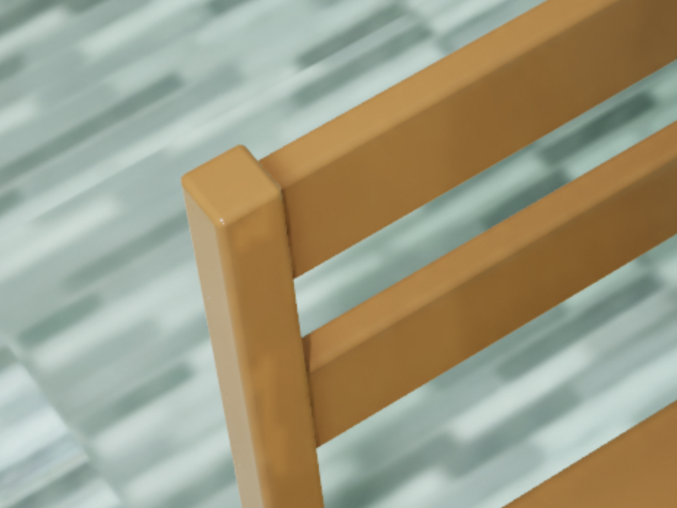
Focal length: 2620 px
Q1. In terms of distance to the camera, which is greater: the spot at (383, 118) or the spot at (511, 435)?
A1. The spot at (511, 435)

Q2. The spot at (85, 41) to the spot at (558, 457), how far? Answer in meters.
A2. Roughly 0.56 meters

Q3. Judge whether the spot at (243, 73) lies more than 1 meter away from the camera. (yes/no)
A3. Yes

Q4. How far does the spot at (383, 118) sit from the spot at (67, 139)? Answer in meters.
A4. Roughly 1.06 meters

Q5. I want to know how far the spot at (558, 457) is from the camera. Answer in meters.
A5. Roughly 1.92 meters

